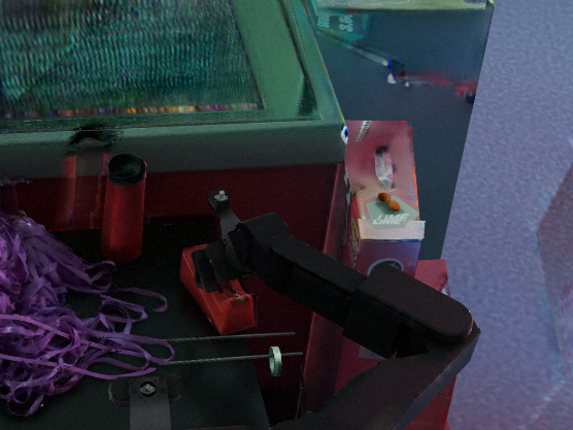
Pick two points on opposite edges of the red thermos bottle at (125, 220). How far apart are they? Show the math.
Actual size ≈ 6.3 cm
Endpoints: (103, 219), (143, 222)
Apparent size = √((143 - 103)² + (222 - 219)²) = 40 px
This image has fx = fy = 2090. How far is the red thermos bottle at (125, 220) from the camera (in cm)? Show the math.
Distance from the camera = focal length · actual size / apparent size = 2090 · 6.3 / 40 = 329.2 cm
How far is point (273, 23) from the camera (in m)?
3.586
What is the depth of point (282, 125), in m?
3.380
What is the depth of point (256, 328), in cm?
366.6
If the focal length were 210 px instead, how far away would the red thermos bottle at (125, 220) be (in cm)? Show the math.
Distance from the camera = focal length · actual size / apparent size = 210 · 6.3 / 40 = 33.1 cm
